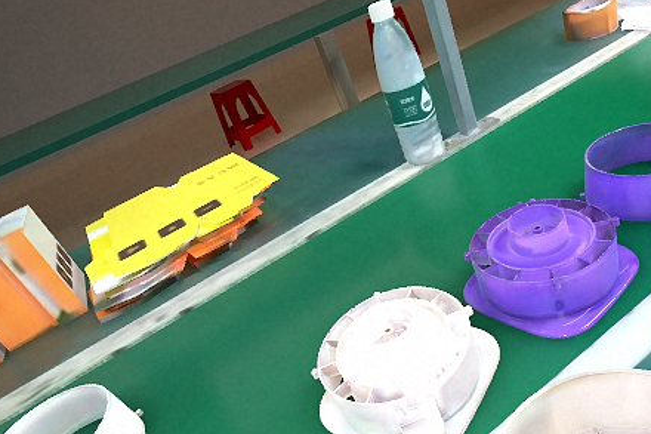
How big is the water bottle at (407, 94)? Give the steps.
True size ~ 20.6 cm
Edges: (383, 20), (430, 162)
Size in the image = sqrt((430 - 383)**2 + (162 - 20)**2) = 150 px
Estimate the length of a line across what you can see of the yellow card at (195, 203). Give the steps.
True size ~ 25.3 cm
Edges: (105, 250), (261, 169)
Size in the image = sqrt((261 - 105)**2 + (250 - 169)**2) = 176 px
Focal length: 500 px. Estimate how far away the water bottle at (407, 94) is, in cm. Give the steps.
Distance from the camera = focal length * true size / size in the image = 500 * 20.6 / 150 = 68.7 cm
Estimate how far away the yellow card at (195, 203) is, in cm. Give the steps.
Distance from the camera = focal length * true size / size in the image = 500 * 25.3 / 176 = 71.9 cm
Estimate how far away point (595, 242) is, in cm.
42.0
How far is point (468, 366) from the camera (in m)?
0.372
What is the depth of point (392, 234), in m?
0.629
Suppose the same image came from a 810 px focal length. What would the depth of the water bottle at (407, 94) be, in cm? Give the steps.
Distance from the camera = focal length * true size / size in the image = 810 * 20.6 / 150 = 111.2 cm
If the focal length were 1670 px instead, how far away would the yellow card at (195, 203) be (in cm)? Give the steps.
Distance from the camera = focal length * true size / size in the image = 1670 * 25.3 / 176 = 240.1 cm
